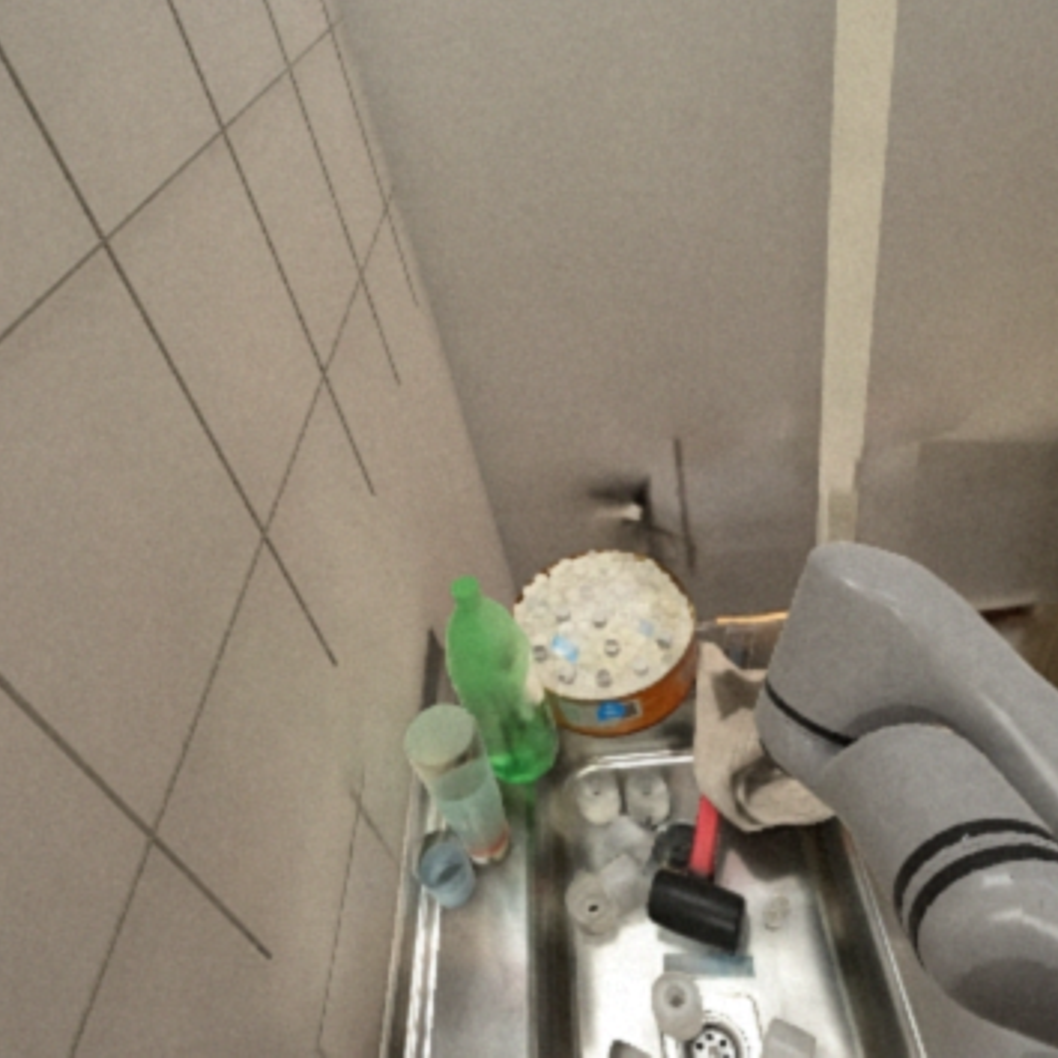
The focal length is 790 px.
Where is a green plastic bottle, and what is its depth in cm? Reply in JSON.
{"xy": [494, 644], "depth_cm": 78.8}
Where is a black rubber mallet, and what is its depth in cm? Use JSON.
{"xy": [667, 895], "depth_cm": 84.5}
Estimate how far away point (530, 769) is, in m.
0.898
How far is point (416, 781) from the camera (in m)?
0.912
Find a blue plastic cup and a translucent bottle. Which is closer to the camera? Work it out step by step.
Blue plastic cup: at (437, 859), depth ≈ 85.6 cm
Translucent bottle: at (452, 763), depth ≈ 72.3 cm
Depths: 72.3 < 85.6
Closer to the camera: translucent bottle
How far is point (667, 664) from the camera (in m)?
0.921
